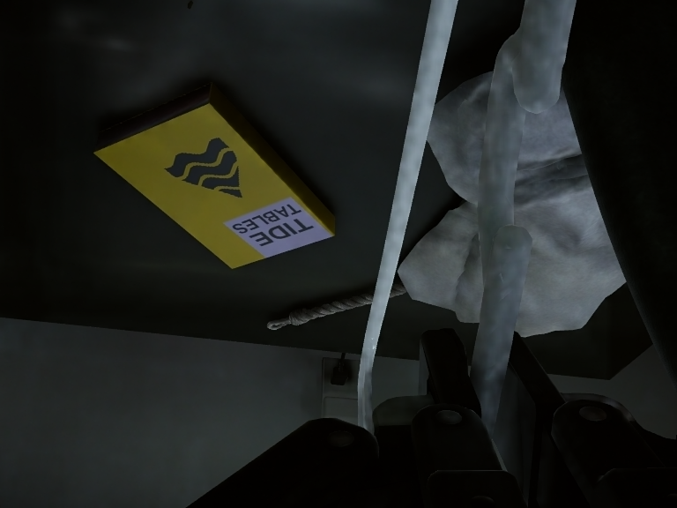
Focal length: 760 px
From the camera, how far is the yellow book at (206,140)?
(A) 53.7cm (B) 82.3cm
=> A
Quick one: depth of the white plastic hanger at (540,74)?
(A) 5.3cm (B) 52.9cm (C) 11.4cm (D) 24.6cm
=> C
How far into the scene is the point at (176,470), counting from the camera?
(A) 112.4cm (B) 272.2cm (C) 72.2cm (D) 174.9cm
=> A
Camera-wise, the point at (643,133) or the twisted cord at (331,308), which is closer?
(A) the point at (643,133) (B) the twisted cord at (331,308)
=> A
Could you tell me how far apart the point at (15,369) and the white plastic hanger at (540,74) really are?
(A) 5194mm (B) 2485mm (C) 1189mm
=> C
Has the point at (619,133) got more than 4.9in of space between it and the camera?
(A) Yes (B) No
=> A
